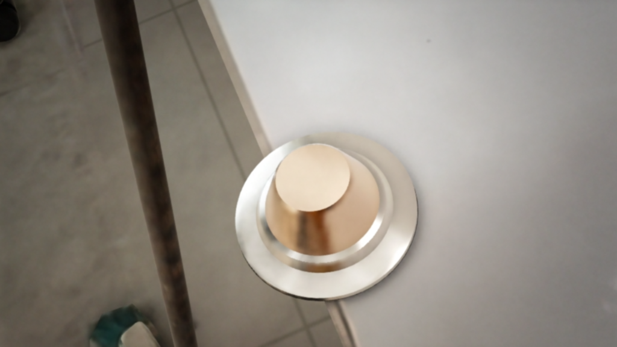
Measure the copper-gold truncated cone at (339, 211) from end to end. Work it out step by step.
True size ≈ 4.5 cm
Edges: (241, 250), (412, 182)
Size in pixels = √((412 − 241)² + (250 − 182)²) = 184 px
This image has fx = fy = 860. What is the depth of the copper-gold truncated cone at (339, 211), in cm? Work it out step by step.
Depth = focal length × true size ÷ size in pixels = 860 × 4.5 ÷ 184 = 21.0 cm
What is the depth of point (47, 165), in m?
1.138
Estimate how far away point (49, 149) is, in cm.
115.0
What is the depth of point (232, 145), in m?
1.104
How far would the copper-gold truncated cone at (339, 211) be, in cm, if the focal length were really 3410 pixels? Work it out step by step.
Depth = focal length × true size ÷ size in pixels = 3410 × 4.5 ÷ 184 = 83.4 cm
